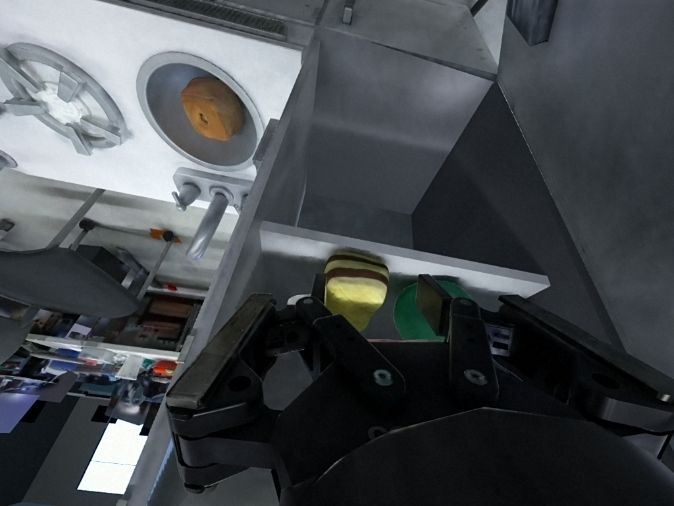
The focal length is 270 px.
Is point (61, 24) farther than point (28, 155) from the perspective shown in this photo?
No

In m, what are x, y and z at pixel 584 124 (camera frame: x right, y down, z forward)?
(0.168, -0.088, 0.181)

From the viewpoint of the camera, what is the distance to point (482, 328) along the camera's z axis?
9.6 cm

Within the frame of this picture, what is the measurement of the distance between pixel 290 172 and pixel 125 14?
229mm

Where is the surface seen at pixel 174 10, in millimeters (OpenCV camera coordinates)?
(-179, -266, 291)

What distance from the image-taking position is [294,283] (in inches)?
10.48

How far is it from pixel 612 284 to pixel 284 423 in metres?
0.21

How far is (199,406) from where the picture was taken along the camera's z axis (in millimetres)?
66

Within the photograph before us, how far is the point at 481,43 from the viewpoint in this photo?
414mm

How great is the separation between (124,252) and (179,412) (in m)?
2.02

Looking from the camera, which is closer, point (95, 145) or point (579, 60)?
point (579, 60)

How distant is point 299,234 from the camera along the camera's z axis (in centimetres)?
20.1

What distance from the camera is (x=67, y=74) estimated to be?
30.7 cm

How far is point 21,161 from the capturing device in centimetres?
46.6

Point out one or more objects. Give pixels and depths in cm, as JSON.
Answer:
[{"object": "tap spout", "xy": [199, 239], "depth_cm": 33.2}, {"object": "brown round plushy", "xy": [205, 106], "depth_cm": 35.2}, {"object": "tap knob", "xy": [185, 200], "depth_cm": 43.2}]

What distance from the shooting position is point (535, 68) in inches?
9.59

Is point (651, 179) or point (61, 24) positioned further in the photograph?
point (61, 24)
